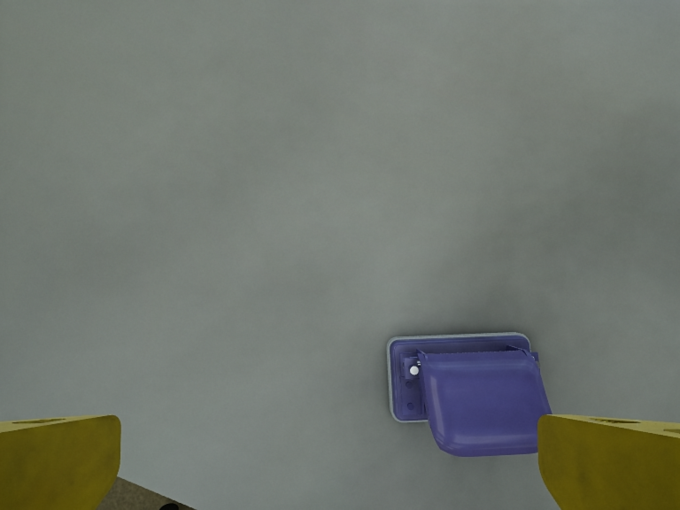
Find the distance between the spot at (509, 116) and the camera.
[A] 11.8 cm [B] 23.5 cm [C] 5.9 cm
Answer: [B] 23.5 cm
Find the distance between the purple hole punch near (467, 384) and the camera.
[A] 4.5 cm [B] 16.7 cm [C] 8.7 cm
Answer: [B] 16.7 cm
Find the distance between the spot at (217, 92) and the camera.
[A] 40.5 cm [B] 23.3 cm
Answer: [B] 23.3 cm
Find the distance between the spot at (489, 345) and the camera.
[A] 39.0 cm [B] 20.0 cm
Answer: [B] 20.0 cm
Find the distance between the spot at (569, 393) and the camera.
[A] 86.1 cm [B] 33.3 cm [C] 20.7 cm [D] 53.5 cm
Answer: [C] 20.7 cm
